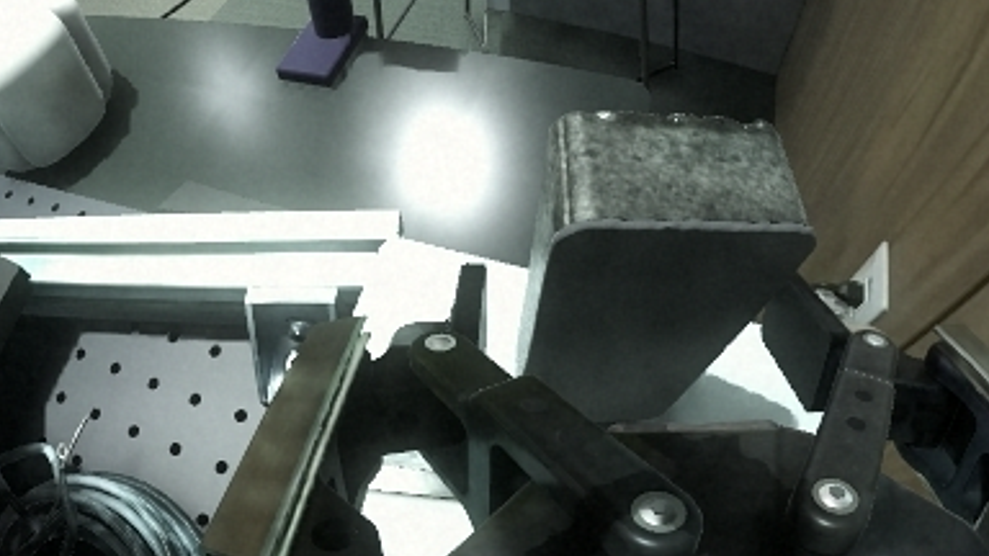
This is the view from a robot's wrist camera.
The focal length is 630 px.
How much should the hand move in the plane perpendicular to the gripper's axis to point right at the white rounded container at pixel column 9, row 19? Answer in millimeters.
Answer: Left: 335 mm, up: 89 mm.
Still short of the white rounded container at pixel column 9, row 19 after the jaws advance 260 mm straight ahead?
Answer: No.
Please find the distance between the spot at column 467, row 258 and the gripper's fingertips. Answer in millimeters.
Answer: 90 mm.
